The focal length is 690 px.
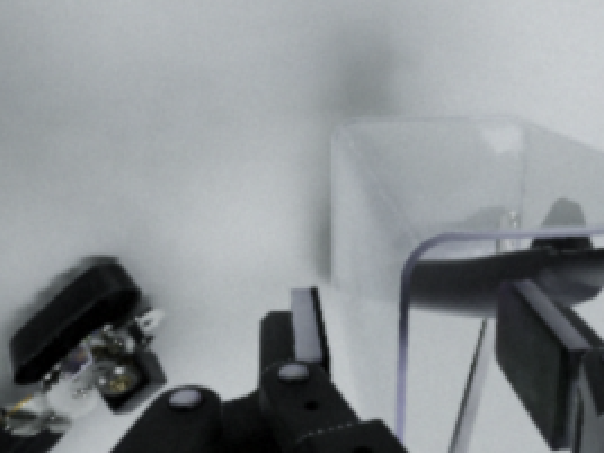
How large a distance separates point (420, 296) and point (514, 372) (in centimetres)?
10.8

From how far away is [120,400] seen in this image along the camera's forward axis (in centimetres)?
33.8

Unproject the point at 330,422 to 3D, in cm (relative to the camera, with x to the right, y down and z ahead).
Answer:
(0.4, 3.0, 10.6)

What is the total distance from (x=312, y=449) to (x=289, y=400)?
0.020 m

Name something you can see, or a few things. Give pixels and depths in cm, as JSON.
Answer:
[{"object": "black can opener", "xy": [1, 447], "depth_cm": 31.6}, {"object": "black ladle", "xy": [573, 271], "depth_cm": 21.0}]

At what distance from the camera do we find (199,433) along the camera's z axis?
10.5 centimetres

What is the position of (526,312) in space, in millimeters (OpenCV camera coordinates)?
(47, 18, 147)

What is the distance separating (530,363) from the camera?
0.476 feet

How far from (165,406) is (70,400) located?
0.785 ft

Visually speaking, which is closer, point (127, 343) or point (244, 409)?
point (244, 409)

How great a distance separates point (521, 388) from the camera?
15.1cm

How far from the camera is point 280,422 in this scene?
107 millimetres

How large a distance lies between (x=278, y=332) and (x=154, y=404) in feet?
0.136

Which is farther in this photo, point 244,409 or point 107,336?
point 107,336

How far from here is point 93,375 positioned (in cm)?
31.2

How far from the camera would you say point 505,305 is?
160 millimetres

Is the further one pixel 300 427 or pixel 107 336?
pixel 107 336

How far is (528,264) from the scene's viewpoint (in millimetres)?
220
